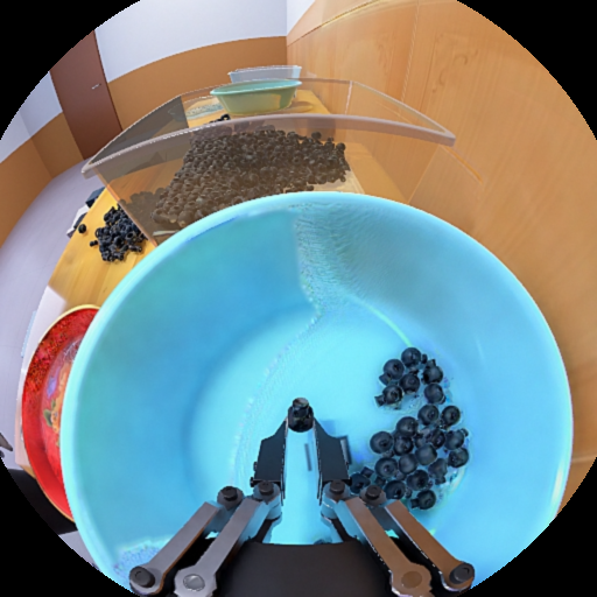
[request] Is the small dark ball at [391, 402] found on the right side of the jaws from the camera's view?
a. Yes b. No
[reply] a.
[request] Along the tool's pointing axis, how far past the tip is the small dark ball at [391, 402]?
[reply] 15 millimeters.
